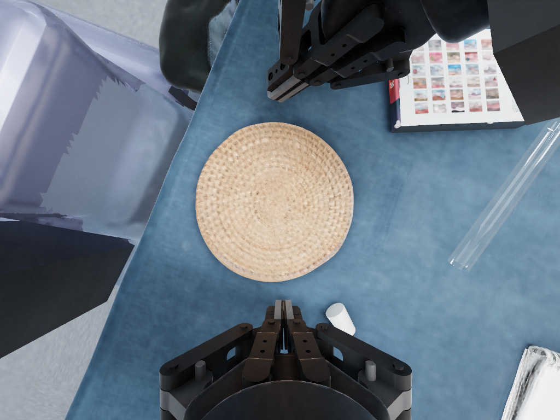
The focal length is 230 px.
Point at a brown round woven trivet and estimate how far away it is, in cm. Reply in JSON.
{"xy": [285, 197], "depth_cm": 23.2}
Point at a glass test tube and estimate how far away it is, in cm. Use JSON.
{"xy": [502, 203], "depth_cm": 23.7}
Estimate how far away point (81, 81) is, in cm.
25.1
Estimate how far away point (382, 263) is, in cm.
24.4
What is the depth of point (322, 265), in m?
0.239
